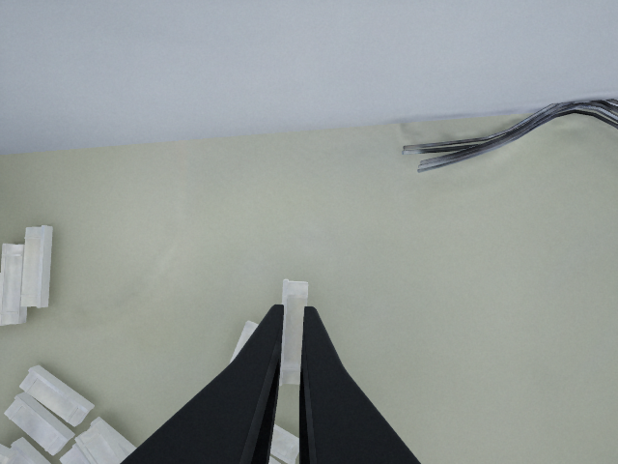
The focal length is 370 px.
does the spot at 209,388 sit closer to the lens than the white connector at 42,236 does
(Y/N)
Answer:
Y
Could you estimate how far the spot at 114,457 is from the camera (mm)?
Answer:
128 millimetres
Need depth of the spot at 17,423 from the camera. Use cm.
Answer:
13.3 centimetres
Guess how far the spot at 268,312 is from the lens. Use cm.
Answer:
10.0 centimetres
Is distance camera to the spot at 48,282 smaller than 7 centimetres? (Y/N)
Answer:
N
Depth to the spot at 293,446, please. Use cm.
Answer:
13.3 centimetres
